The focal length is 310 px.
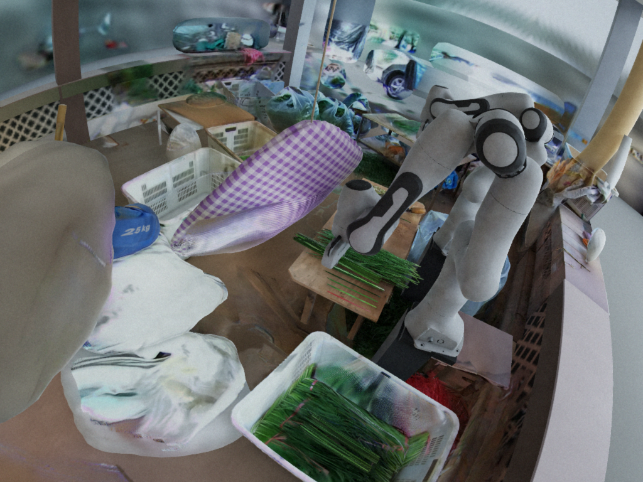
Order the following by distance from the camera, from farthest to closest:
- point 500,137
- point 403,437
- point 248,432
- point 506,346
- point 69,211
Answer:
1. point 506,346
2. point 403,437
3. point 248,432
4. point 69,211
5. point 500,137

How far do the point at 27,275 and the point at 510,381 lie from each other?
170.3 centimetres

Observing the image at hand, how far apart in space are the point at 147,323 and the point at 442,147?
956 mm

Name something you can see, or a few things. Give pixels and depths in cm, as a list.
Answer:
- white plastic basket (434, 447): 86.7 cm

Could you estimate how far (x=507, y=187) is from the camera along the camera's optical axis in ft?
1.824

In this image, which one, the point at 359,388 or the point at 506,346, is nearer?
the point at 359,388

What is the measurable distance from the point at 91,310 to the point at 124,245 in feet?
0.858

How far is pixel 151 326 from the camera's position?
2.792 ft

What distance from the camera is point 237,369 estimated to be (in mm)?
1048

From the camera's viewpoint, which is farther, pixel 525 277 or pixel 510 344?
pixel 525 277

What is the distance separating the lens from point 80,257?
55.1cm

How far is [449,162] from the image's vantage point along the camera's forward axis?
1.971ft

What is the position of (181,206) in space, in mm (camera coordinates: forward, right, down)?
(1897, -937, -233)

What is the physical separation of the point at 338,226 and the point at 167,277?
0.579 meters

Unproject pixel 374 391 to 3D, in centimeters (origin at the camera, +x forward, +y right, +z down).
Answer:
(106.3, 20.2, 57.6)

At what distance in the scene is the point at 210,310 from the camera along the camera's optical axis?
1.043 metres

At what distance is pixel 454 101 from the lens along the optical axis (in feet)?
3.349

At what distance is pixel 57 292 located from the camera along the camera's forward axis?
492 mm
